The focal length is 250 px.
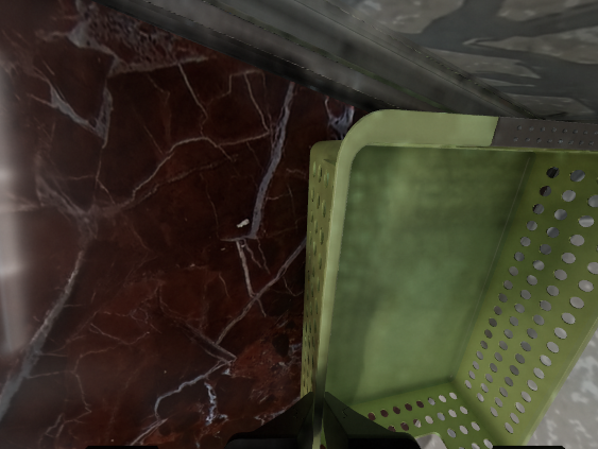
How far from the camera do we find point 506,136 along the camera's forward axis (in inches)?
3.74

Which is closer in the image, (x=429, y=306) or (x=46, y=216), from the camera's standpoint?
(x=46, y=216)

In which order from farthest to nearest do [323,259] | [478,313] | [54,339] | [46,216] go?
[478,313], [54,339], [46,216], [323,259]

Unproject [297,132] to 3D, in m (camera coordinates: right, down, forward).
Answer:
(0.000, -0.059, 0.160)

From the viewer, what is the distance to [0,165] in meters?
0.133

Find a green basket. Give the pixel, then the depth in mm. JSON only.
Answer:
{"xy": [420, 296], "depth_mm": 229}

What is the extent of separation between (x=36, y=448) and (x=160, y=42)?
29.7 cm

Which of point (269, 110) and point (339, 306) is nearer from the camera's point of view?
point (269, 110)

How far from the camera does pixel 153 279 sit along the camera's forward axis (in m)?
0.171

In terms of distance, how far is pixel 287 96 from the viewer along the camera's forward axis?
15.1 centimetres

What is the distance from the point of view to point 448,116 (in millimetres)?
88

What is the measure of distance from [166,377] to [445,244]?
10.22 inches

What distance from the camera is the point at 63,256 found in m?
0.154

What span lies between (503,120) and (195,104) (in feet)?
0.485

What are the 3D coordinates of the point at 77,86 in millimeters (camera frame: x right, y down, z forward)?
(-107, -67, 129)

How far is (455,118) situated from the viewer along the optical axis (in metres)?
0.089

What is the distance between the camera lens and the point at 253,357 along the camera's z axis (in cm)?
21.6

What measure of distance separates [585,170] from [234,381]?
321 millimetres
